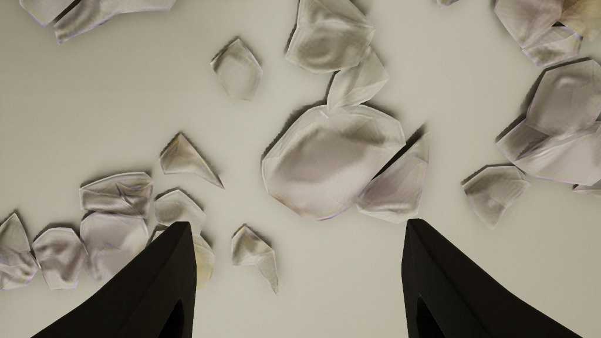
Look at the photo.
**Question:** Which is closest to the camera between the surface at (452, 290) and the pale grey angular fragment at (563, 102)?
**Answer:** It looks like the surface at (452, 290) is nearer.

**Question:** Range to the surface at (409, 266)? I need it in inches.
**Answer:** Around 4.3 in.

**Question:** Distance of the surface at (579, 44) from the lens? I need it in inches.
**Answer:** It's 8.0 in away.

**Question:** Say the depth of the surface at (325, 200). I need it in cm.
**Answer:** The depth is 22.9 cm.

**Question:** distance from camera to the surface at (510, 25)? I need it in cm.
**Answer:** Around 19.6 cm.

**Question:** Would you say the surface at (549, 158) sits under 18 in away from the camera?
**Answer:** yes

